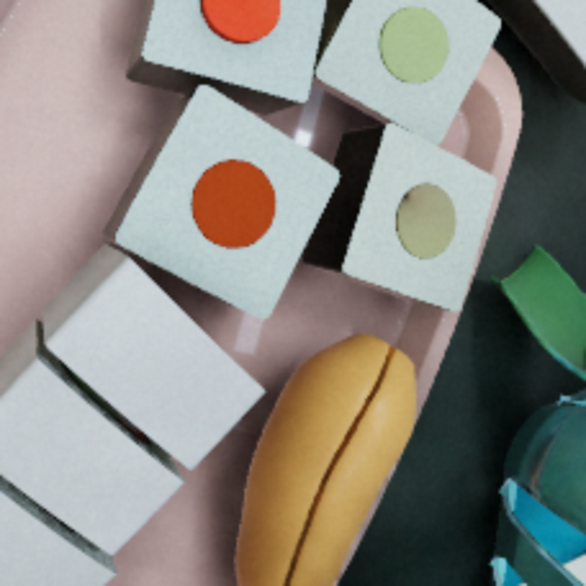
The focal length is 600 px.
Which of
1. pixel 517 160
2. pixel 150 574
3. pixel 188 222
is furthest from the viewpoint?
pixel 517 160

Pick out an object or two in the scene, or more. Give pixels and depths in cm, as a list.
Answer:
- white sushi slice (152, 381): 10.4 cm

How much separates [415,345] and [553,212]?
76 millimetres

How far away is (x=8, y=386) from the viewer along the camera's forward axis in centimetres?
9.5

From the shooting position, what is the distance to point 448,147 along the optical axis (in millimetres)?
169

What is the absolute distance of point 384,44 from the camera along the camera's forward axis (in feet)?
0.417

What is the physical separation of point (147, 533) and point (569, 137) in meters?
0.185

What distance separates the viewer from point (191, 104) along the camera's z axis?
116 mm

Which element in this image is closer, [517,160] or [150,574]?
[150,574]

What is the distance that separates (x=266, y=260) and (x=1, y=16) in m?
0.081

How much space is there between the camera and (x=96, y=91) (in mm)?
127

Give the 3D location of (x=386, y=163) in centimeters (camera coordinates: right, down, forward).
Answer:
(2.2, -3.0, 13.6)

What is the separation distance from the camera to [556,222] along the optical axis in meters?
0.196

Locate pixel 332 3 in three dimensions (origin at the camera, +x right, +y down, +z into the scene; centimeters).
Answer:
(1.0, -6.9, 13.2)

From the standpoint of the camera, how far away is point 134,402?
10.3cm

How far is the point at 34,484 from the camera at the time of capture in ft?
0.319

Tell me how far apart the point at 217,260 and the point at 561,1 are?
0.118m
